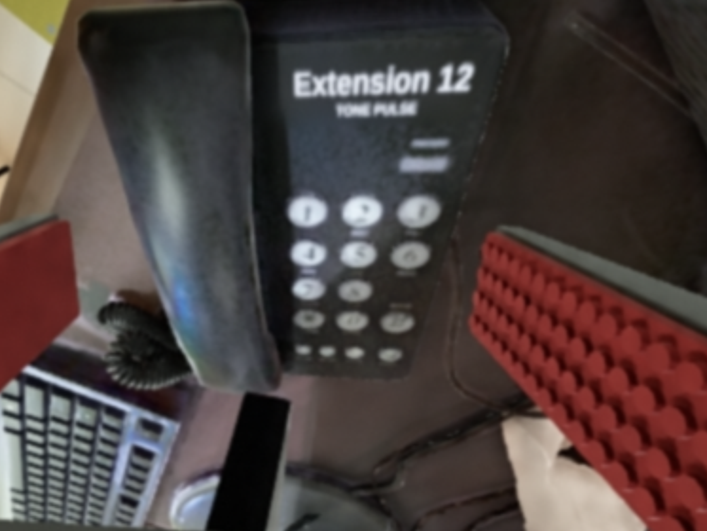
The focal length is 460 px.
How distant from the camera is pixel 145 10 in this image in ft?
0.390

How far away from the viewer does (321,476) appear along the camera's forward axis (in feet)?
1.247

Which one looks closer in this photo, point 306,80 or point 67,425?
point 306,80

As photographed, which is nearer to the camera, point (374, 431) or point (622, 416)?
point (622, 416)

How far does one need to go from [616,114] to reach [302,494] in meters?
0.335

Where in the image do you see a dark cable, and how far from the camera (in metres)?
(514, 406), 0.316 metres

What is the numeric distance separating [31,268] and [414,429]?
0.315 metres

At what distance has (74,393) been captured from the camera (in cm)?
28.7

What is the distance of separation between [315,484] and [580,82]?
32.7 cm

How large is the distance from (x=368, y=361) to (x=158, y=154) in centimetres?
17.0

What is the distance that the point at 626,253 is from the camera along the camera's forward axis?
0.841 ft

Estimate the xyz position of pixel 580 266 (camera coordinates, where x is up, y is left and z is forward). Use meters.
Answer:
(0.000, -0.031, 0.074)

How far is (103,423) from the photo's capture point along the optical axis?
301mm

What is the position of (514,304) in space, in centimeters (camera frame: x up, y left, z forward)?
(-0.7, -2.5, 8.4)

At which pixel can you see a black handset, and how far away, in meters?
[152,78], 0.122 meters

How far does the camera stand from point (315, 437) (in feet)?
1.156

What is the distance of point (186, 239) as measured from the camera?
15.3 cm

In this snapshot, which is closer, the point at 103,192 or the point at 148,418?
the point at 103,192

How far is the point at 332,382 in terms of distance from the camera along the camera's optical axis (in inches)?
12.33
